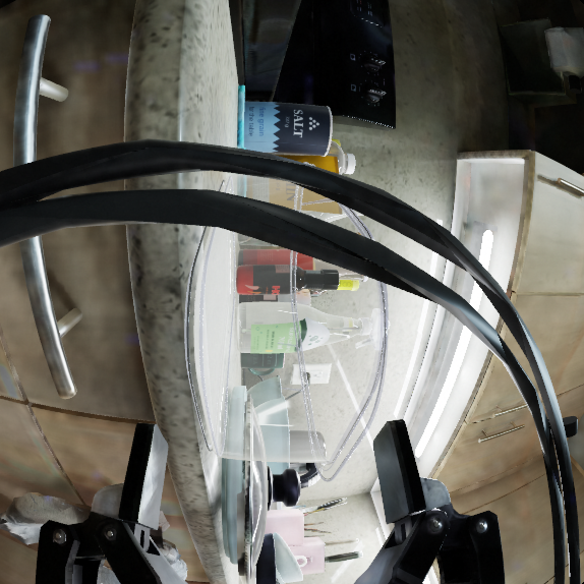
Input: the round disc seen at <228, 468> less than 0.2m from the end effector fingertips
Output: Yes
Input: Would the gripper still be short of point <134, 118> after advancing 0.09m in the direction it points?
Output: No
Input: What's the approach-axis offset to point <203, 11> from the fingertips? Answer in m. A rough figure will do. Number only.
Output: 0.08
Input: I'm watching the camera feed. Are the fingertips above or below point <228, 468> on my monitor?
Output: Above
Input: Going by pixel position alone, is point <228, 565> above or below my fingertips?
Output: Below
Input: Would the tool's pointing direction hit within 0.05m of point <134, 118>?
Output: No
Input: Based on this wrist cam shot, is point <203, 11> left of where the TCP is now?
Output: Yes
